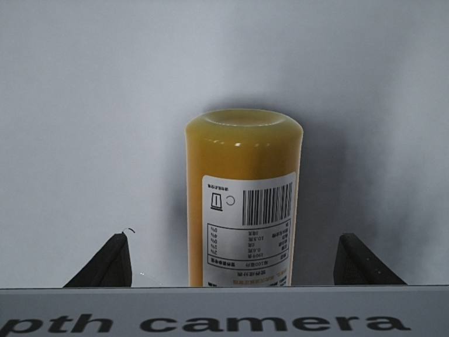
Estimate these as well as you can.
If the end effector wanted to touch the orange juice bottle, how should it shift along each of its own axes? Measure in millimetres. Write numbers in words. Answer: Right nine millimetres / up eight millimetres / forward fifteen millimetres.
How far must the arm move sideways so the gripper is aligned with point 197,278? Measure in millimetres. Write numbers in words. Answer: Left sixteen millimetres.
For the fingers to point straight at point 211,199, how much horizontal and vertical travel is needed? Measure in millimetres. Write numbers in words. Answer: Left eight millimetres / up twelve millimetres.
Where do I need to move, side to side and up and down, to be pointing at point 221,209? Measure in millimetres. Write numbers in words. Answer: Left four millimetres / up nine millimetres.
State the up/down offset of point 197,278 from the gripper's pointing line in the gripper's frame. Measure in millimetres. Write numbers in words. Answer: Down thirty-two millimetres.
